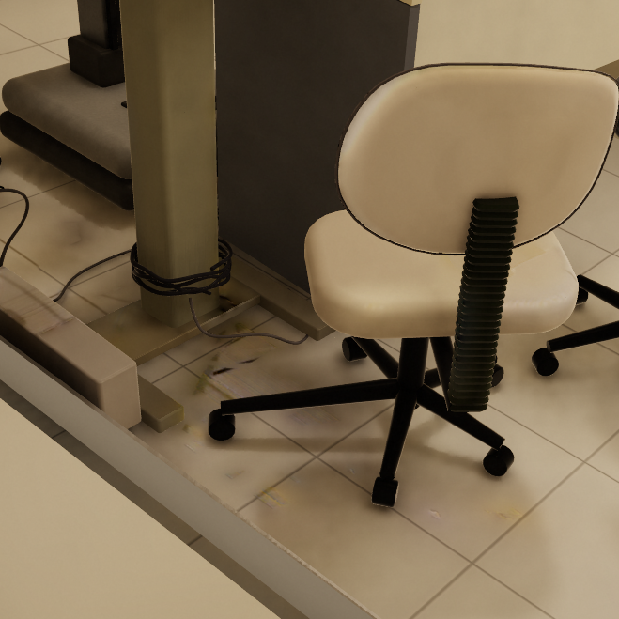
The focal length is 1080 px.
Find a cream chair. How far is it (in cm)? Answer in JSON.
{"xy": [444, 222], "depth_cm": 135.9}
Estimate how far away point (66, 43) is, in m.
3.15
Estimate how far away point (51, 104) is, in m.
2.44
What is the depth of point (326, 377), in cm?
208.5
